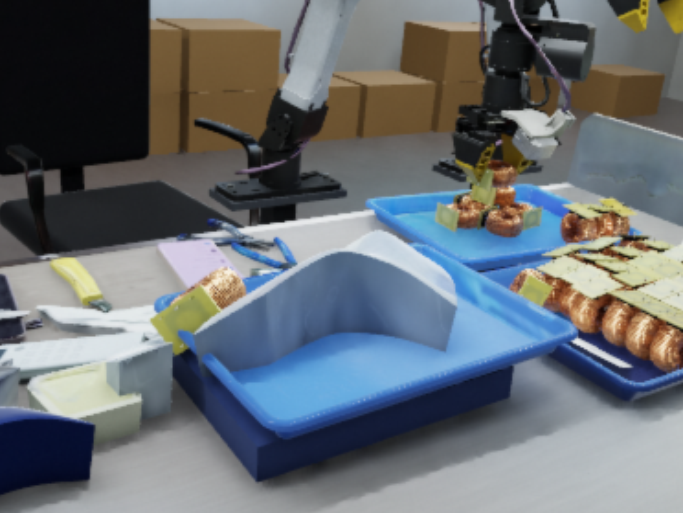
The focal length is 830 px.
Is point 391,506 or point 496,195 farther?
point 496,195

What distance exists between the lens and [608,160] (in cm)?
143.7

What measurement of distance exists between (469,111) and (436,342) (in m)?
0.428

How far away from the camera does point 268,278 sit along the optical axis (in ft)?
2.784

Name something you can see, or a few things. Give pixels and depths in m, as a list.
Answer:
- curved grey sheet (329, 296): 0.769 m
- blue tray (380, 376): 0.727 m
- office chair (39, 41): 1.904 m
- finished coil (503, 179): 1.118 m

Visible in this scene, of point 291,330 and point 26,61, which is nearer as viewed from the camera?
point 291,330

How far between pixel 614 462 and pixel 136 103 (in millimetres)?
1697

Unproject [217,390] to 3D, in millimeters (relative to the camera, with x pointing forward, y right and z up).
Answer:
(695, -104, -112)

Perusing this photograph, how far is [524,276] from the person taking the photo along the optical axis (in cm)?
94.3

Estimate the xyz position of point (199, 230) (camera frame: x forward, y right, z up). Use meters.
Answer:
(1.863, -0.321, 0.058)

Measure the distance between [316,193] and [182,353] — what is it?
0.612 metres

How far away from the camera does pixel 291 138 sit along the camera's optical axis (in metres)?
1.248

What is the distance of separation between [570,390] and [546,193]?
0.601 meters

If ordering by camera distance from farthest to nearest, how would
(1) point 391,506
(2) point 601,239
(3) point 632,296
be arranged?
(2) point 601,239 > (3) point 632,296 > (1) point 391,506

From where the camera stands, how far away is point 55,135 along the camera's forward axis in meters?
2.007

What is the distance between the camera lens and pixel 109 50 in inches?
79.62

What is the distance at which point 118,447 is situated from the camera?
666 millimetres

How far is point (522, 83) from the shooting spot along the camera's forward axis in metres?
1.066
